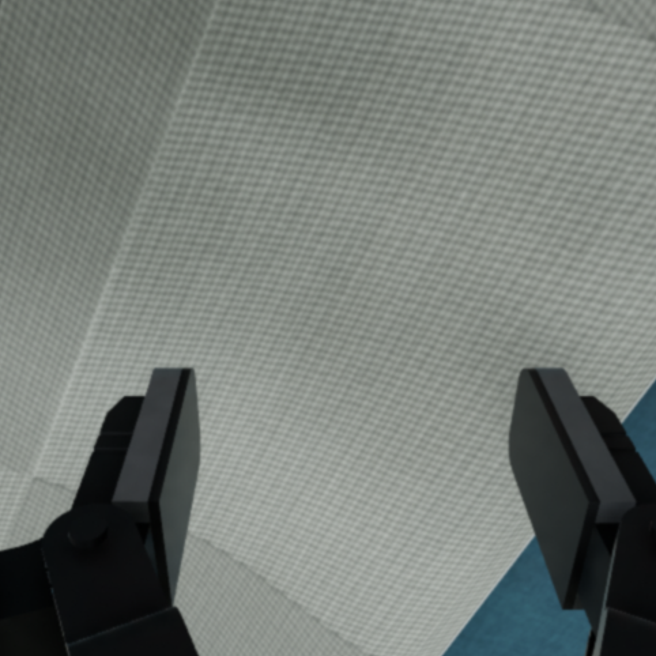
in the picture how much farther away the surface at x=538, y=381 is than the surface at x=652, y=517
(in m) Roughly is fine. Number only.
0.03

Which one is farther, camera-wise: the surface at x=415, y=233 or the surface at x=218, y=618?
surface at x=218, y=618

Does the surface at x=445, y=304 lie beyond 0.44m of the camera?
No.

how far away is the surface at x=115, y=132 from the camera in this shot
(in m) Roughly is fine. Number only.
0.21

